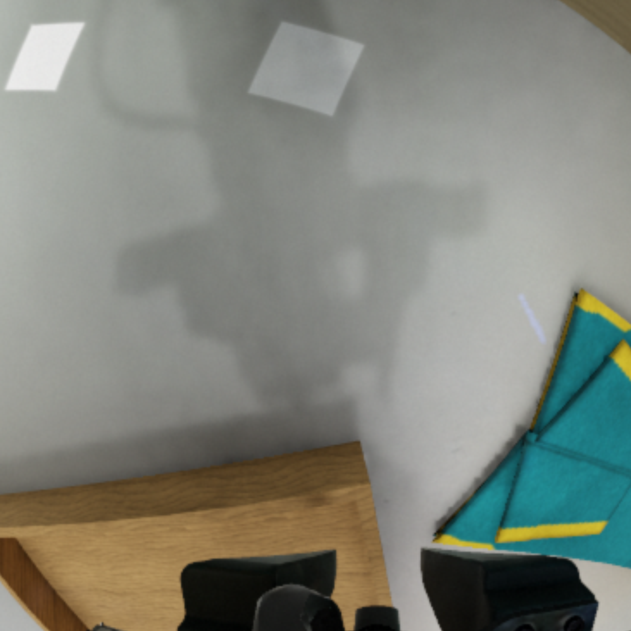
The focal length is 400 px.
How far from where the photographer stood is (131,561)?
21.7 cm

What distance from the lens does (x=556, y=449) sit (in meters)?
0.193

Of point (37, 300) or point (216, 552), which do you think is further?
point (216, 552)

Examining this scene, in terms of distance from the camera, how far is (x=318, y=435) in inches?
7.95

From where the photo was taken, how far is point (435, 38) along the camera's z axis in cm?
15.7

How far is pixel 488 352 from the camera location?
0.633 feet

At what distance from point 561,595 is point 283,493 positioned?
5.07 inches

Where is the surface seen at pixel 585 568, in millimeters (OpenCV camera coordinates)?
(235, 217, 240)

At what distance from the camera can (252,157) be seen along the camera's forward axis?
171 millimetres

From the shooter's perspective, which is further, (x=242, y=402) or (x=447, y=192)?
(x=242, y=402)

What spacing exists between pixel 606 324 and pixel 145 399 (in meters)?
0.255

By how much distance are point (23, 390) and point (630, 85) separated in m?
0.395

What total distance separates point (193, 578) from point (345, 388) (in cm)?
12.4

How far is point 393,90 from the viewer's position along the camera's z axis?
16.4cm

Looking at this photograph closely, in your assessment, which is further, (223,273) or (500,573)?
(223,273)

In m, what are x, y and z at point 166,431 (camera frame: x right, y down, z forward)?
(-0.083, 0.059, 0.200)

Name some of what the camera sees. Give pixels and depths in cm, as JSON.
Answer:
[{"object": "shirt", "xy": [612, 481], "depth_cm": 20.1}]

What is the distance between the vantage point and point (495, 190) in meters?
0.174
